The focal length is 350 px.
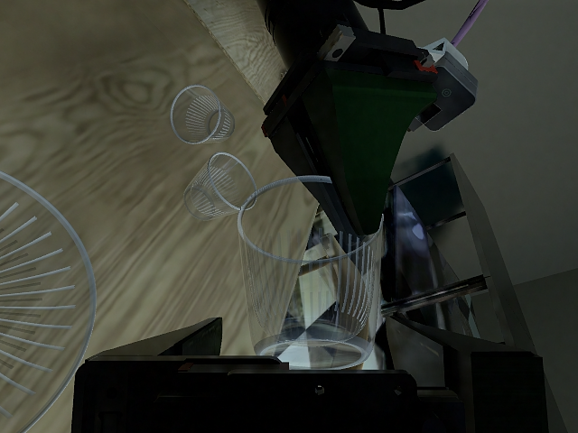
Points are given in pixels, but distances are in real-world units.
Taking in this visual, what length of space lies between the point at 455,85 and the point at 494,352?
0.644 ft

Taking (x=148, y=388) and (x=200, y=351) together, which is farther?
(x=200, y=351)

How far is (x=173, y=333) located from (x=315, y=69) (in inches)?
5.38

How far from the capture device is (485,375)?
105 millimetres

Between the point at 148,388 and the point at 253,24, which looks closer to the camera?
the point at 148,388

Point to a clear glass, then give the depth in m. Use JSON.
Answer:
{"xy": [299, 255], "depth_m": 0.159}

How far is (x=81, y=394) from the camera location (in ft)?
0.329

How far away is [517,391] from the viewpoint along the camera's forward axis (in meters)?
0.104

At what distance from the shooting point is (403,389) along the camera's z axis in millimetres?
89

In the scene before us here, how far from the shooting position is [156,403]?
0.089 metres

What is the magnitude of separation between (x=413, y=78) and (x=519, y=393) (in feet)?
0.567

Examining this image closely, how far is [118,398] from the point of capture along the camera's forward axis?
0.100 m

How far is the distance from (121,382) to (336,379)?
0.203ft

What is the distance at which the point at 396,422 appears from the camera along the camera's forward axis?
0.088 metres

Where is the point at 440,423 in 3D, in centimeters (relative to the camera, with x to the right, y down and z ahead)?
(3.6, 5.0, 8.3)

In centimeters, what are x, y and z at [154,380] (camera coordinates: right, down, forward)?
(-3.9, 4.8, 10.2)

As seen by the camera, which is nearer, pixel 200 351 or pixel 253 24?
pixel 200 351

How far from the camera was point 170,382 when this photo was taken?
0.335ft
